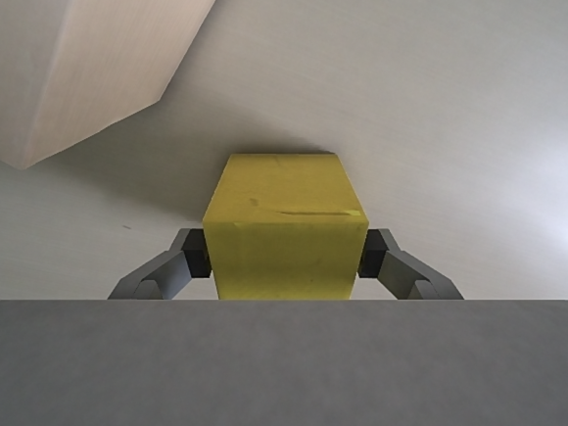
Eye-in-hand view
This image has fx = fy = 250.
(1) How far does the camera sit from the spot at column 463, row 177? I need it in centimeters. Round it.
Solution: Depth: 15 centimeters.
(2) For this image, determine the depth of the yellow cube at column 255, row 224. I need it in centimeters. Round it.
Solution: That's 9 centimeters.
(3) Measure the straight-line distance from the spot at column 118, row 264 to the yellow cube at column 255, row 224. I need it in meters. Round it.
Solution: Close to 0.16 meters.
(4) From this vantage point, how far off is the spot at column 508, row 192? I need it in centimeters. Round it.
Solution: It's 16 centimeters away.
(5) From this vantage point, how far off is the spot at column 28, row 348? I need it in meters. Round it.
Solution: The depth is 0.06 meters.
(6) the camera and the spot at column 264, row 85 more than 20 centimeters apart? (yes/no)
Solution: No.
